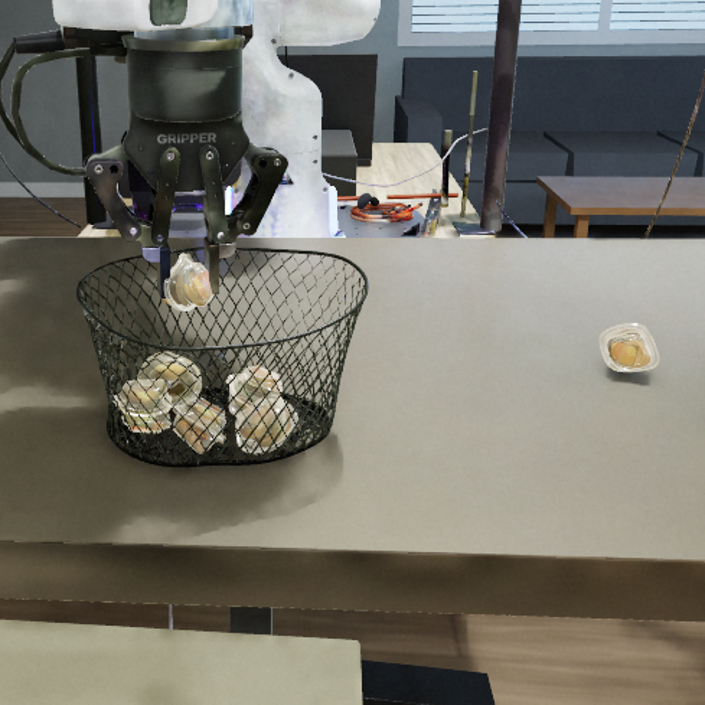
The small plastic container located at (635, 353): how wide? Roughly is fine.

approximately 4 centimeters

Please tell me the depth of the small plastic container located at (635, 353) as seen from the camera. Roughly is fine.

approximately 69 centimeters

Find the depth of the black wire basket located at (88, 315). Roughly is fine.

approximately 55 centimeters

